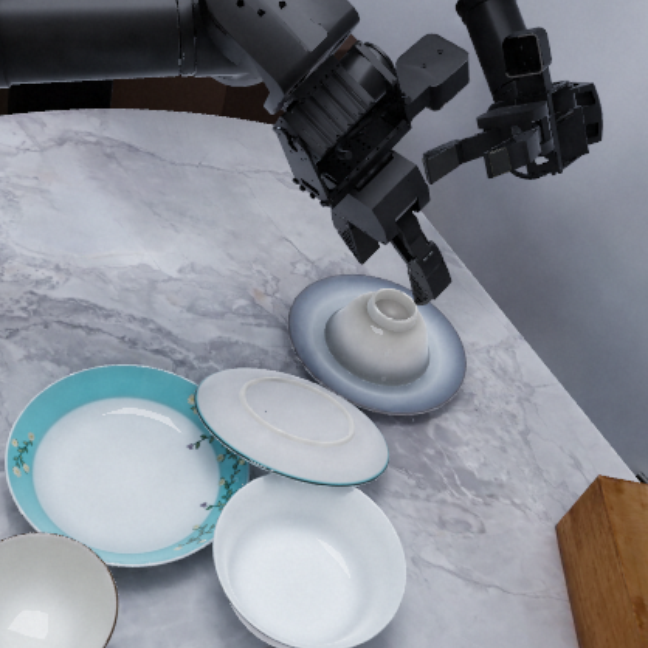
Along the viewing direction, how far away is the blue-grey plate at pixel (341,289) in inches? About 39.6 inches
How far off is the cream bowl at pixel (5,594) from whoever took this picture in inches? About 25.7 inches
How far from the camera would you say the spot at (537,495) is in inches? About 35.2 inches
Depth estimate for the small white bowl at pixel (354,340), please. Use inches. About 36.2 inches
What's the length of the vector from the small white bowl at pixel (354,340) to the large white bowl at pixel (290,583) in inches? About 10.7 inches
